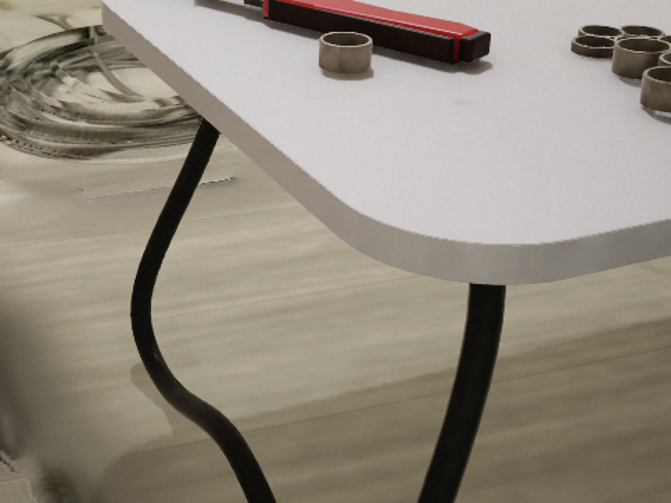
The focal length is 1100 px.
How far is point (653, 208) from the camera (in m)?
0.393
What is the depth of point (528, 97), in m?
0.498
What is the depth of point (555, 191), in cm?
40.5
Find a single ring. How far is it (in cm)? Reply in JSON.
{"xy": [354, 57], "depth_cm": 52.0}
